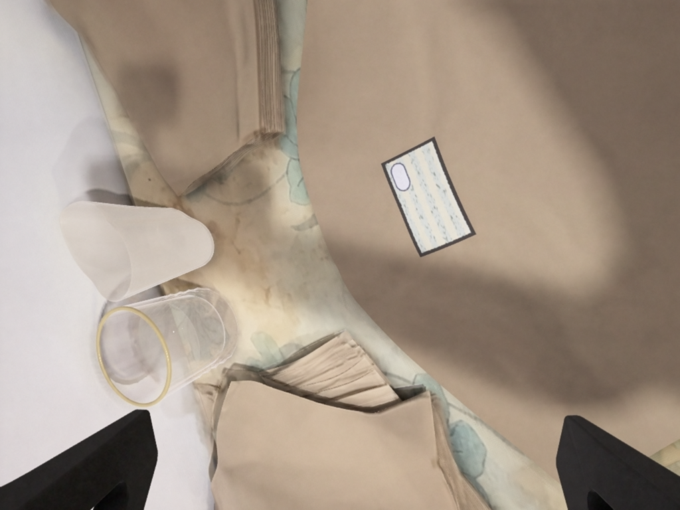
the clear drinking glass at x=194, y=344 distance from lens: 45 cm.
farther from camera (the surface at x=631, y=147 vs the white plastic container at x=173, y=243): The white plastic container at x=173, y=243.
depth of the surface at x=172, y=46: 44 cm.
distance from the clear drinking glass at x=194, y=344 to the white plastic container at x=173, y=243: 9 cm.
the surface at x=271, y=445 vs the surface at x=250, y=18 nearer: The surface at x=250, y=18.
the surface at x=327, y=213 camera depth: 44 cm.
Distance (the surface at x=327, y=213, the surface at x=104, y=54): 28 cm.
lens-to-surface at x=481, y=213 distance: 38 cm.
